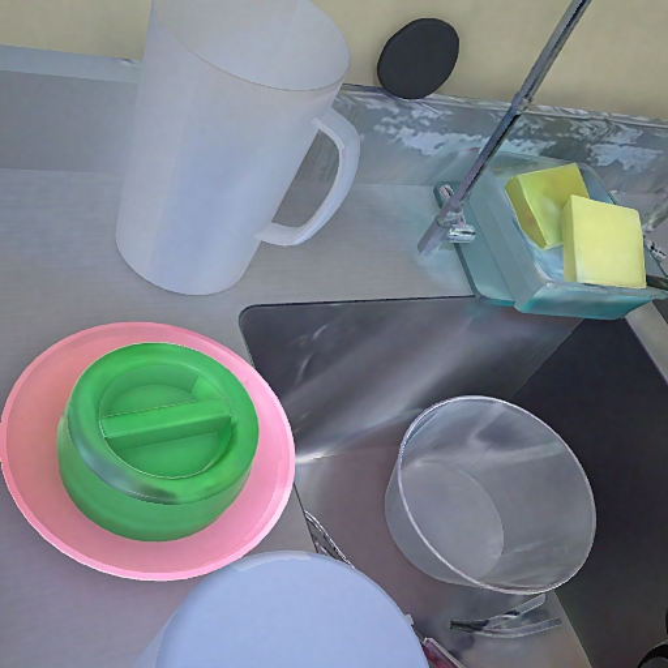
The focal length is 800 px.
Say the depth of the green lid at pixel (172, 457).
520 mm.
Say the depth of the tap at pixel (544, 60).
644 mm.
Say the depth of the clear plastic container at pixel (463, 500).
1010 mm.
